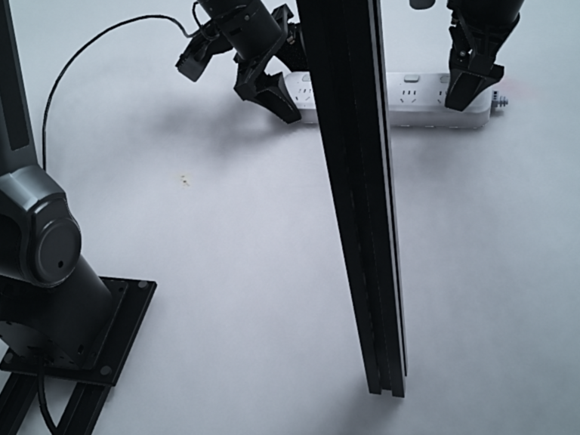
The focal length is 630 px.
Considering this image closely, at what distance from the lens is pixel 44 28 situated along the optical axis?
3.434 feet

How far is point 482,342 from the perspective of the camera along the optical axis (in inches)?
21.58

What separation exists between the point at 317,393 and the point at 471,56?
0.352 metres

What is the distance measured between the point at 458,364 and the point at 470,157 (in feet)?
0.822

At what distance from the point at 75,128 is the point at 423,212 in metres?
0.486

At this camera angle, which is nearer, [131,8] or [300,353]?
[300,353]

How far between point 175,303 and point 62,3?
0.706 metres

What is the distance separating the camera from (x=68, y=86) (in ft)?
3.025

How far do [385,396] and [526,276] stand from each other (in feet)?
0.574

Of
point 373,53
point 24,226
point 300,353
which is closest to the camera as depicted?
point 373,53

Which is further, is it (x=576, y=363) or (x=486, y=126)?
(x=486, y=126)

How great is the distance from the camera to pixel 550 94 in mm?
734

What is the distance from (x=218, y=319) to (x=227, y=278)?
4.9 cm

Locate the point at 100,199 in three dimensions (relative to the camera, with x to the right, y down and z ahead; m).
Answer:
(-0.226, -0.021, 0.752)

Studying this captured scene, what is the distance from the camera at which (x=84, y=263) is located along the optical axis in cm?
56.3

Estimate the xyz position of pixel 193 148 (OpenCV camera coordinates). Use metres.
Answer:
(-0.119, -0.086, 0.783)

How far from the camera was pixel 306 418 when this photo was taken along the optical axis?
532mm

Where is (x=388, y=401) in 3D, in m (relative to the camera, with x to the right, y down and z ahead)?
(0.083, 0.154, 0.529)

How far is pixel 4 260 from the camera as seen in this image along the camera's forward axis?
1.598ft

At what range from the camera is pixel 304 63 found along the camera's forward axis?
79.4cm

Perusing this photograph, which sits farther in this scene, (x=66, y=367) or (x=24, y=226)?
(x=66, y=367)

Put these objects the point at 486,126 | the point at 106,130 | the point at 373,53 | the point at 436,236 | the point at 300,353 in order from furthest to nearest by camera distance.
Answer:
1. the point at 106,130
2. the point at 486,126
3. the point at 436,236
4. the point at 300,353
5. the point at 373,53

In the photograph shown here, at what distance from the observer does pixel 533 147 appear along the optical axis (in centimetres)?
68.4
